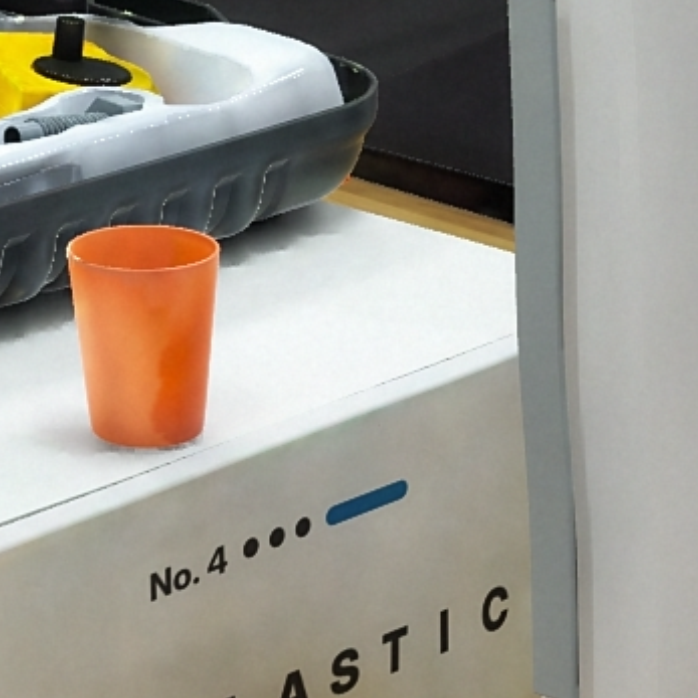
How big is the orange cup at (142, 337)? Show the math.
True span ~ 6.2 cm
Endpoints: (142, 225), (142, 448)
Span in the image = 448 - 225 = 223 px
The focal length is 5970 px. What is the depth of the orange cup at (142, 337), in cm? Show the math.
Depth = focal length * true span / span in the image = 5970 * 6.2 / 223 = 166.0 cm
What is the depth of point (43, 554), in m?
1.533
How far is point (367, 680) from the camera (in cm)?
163.9
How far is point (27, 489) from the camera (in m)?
1.559
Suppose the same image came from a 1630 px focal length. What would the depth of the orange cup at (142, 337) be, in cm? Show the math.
Depth = focal length * true span / span in the image = 1630 * 6.2 / 223 = 45.3 cm
